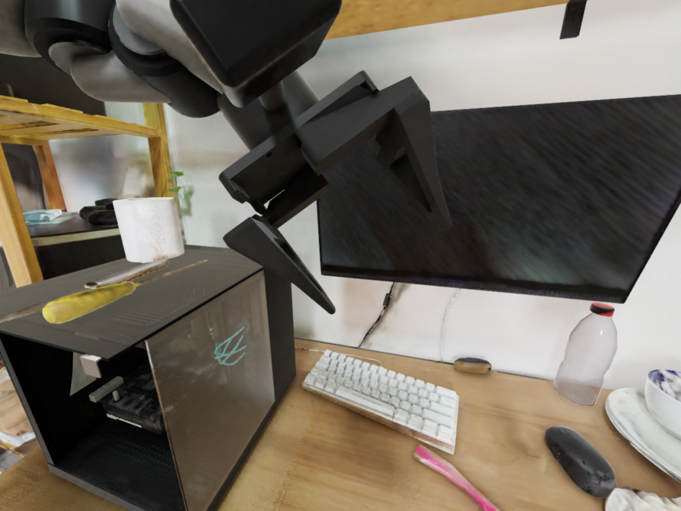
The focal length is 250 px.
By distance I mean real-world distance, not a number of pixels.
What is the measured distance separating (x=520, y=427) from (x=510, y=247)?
1.077 ft

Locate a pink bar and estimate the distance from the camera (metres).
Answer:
(462,481), 0.375 metres

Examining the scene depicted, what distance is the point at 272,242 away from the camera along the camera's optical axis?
14.0 cm

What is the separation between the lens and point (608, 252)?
38.2 cm

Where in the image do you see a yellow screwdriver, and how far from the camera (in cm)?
[54, 314], 22.8 cm

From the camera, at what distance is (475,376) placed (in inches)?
22.95

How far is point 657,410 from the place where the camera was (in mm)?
451

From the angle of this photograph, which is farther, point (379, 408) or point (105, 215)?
point (105, 215)

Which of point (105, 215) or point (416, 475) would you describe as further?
point (105, 215)

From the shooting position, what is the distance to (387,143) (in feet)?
0.548

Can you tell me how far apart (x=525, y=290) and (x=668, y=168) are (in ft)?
0.728

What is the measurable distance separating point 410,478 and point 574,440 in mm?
262

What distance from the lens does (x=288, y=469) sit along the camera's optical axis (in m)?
0.393

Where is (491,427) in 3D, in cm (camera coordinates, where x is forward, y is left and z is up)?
(46.5, -26.9, -30.6)

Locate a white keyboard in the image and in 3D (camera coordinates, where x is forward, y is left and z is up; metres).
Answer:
(426, 410), at (0.462, -0.151, -0.275)

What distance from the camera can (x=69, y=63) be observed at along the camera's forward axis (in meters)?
0.158

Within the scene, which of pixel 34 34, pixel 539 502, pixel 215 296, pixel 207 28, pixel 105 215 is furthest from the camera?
pixel 105 215

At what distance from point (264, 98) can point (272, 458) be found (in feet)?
1.625

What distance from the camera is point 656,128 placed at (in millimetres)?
312

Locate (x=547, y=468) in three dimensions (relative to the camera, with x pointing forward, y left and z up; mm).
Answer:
(402, -316, -325)

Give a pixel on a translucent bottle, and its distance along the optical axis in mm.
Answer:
(596, 354), 476 mm
